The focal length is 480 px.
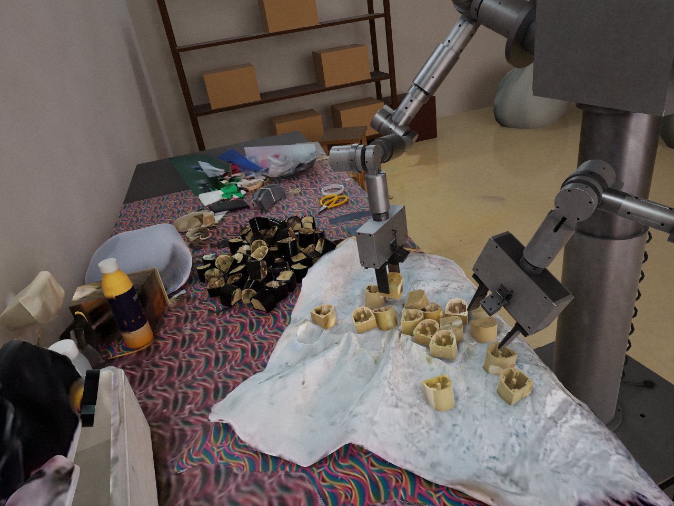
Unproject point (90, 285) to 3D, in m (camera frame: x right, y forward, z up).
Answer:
(-0.613, 1.190, -0.081)

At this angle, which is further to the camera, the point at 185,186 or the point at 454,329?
the point at 185,186

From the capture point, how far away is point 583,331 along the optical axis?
1.102 meters

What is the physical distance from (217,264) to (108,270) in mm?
343

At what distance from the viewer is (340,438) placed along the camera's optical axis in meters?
0.757

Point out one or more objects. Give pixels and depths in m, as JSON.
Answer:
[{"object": "plastic bag", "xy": [287, 161], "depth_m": 2.026}]

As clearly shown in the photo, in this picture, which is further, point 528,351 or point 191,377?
point 191,377

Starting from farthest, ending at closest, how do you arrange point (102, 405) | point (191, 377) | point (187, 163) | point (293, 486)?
1. point (187, 163)
2. point (191, 377)
3. point (102, 405)
4. point (293, 486)

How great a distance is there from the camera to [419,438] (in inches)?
30.93

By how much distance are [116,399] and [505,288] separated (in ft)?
2.115

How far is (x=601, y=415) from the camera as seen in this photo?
1.204 meters

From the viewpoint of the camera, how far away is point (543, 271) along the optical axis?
2.453 feet

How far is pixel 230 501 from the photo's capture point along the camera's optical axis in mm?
744

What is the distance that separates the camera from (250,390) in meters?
0.883

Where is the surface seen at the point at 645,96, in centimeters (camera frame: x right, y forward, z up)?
(50.4, 78.0, 25.5)

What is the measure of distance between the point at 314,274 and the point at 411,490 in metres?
0.590

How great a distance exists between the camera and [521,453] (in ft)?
2.424

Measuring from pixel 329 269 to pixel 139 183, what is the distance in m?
1.509
